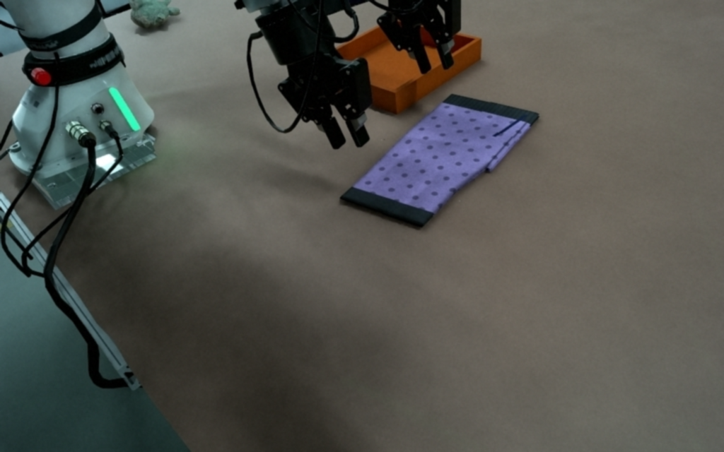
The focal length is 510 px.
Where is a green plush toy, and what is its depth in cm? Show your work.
Position in the image: (141, 9)
Edge pixels: (130, 14), (178, 14)
Span in pixels = 178 - 130 = 48 px
Real span ≈ 11.2 cm
Depth = focal length · real span / span in pixels = 510 · 11.2 / 48 = 119.0 cm
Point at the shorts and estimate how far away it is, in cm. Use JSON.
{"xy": [452, 164], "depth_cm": 69.0}
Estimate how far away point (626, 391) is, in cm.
43.7
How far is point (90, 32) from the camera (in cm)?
72.6
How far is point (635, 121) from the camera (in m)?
0.729
